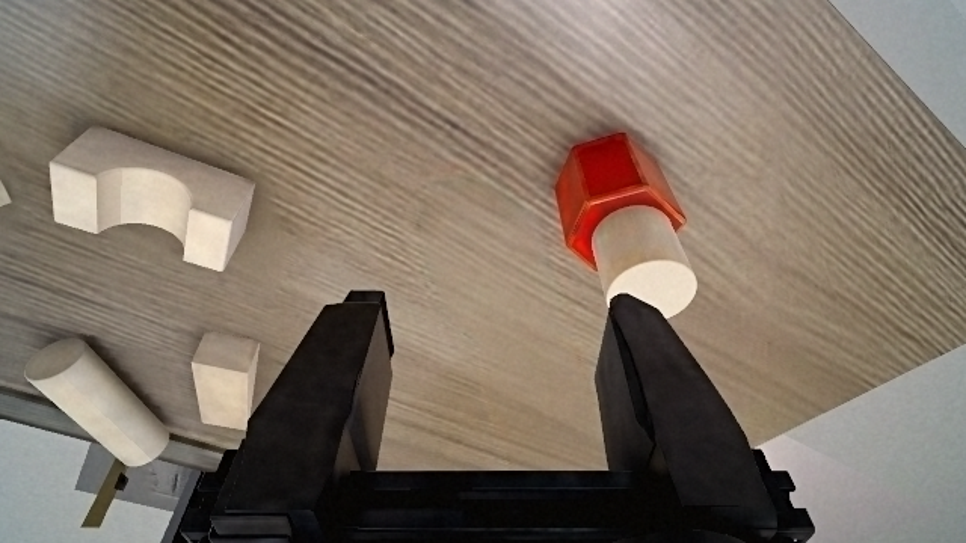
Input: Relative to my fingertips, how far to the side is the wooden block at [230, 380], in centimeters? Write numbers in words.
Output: Fourteen centimetres left.
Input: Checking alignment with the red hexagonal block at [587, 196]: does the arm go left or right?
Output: Right.
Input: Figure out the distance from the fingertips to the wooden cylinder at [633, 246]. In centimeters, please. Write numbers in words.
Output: Seven centimetres.
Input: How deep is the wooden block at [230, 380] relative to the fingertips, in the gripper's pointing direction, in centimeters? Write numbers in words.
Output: Nine centimetres.
